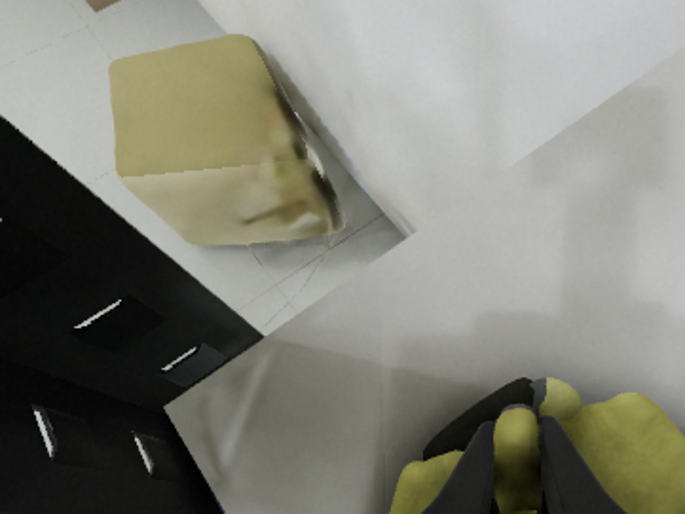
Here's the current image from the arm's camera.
The camera sees the spot at (492, 150) at a depth of 23.3 inches.
The yellowish block near (177, 137) sits 49.1 inches from the camera.
From the lens, the spot at (116, 412) is about 5.7 inches away.
Relative to the camera, the spot at (344, 452) sits at a depth of 5.6 inches.
The picture puts the spot at (370, 173) at a depth of 49.1 inches.
